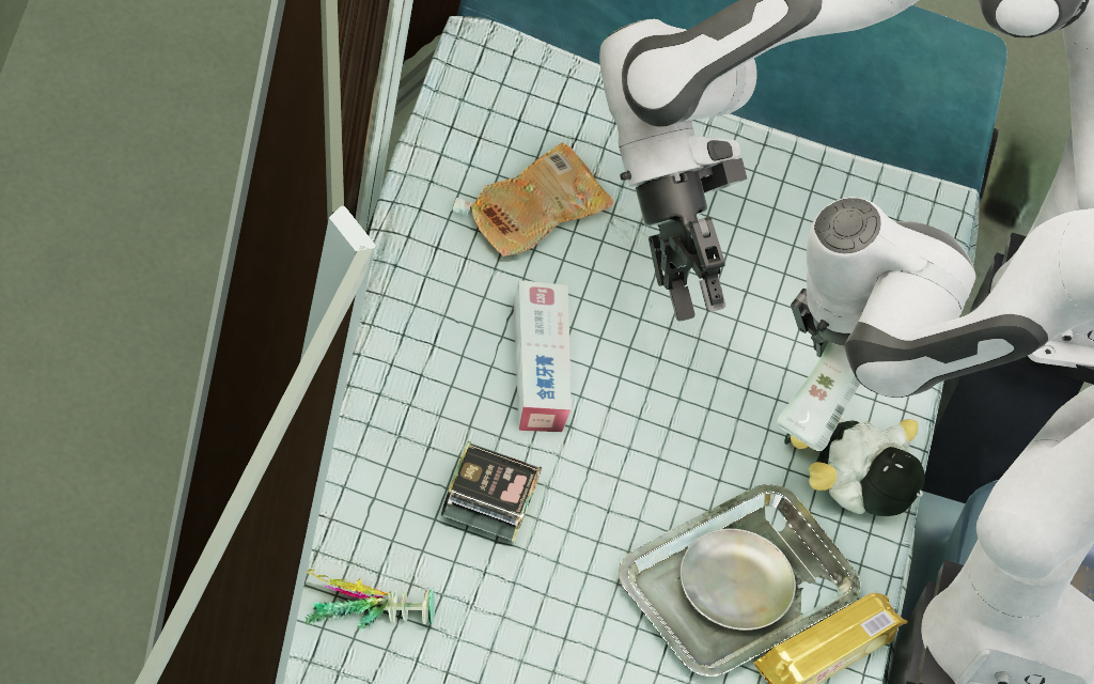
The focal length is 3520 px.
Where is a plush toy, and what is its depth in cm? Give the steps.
Pixel: (874, 464)
Edge pixels: (813, 463), (922, 468)
Apparent size = sqrt((922 - 813)^2 + (468 - 463)^2) = 109 px
Real size: about 13.0 cm
Distance = focal length * real size / apparent size = 3520 * 13.0 / 109 = 419.8 cm
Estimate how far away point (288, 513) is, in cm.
307.9
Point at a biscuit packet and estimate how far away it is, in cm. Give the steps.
Pixel: (876, 630)
Edge pixels: (819, 622), (845, 668)
Apparent size = sqrt((845 - 819)^2 + (668 - 622)^2) = 53 px
Real size: about 6.3 cm
Distance = focal length * real size / apparent size = 3520 * 6.3 / 53 = 418.4 cm
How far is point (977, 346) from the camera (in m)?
3.59
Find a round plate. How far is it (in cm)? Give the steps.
Pixel: (752, 574)
Edge pixels: (680, 579), (794, 579)
Apparent size = 794 - 680 = 114 px
Real size: about 13.2 cm
Distance = focal length * real size / apparent size = 3520 * 13.2 / 114 = 407.6 cm
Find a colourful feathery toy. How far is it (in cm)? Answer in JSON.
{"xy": [353, 606], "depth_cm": 388.1}
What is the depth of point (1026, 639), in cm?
387.5
